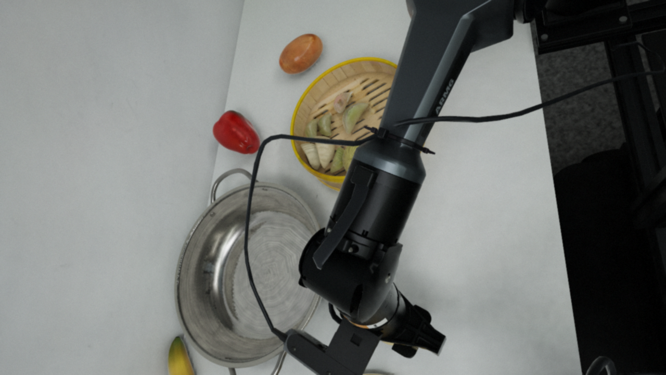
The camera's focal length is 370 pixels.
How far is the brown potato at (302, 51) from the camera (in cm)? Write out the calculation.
Actual span ≈ 9.4 cm
Endpoints: (283, 71), (318, 36)
Span in pixels = √((318 - 283)² + (71 - 36)²) = 49 px
Depth = focal length · actual span / span in pixels = 370 · 9.4 / 49 = 71.0 cm
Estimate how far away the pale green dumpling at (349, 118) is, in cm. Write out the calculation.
Actual span ≈ 4.7 cm
Endpoints: (344, 127), (359, 103)
Span in pixels = √((359 - 344)² + (127 - 103)²) = 28 px
Depth = focal length · actual span / span in pixels = 370 · 4.7 / 28 = 62.1 cm
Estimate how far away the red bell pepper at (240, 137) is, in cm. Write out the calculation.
Actual span ≈ 9.2 cm
Endpoints: (219, 118), (256, 152)
Span in pixels = √((256 - 219)² + (152 - 118)²) = 50 px
Depth = focal length · actual span / span in pixels = 370 · 9.2 / 50 = 68.1 cm
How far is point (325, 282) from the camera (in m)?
0.276
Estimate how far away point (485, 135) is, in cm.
55.5
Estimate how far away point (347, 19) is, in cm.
75.4
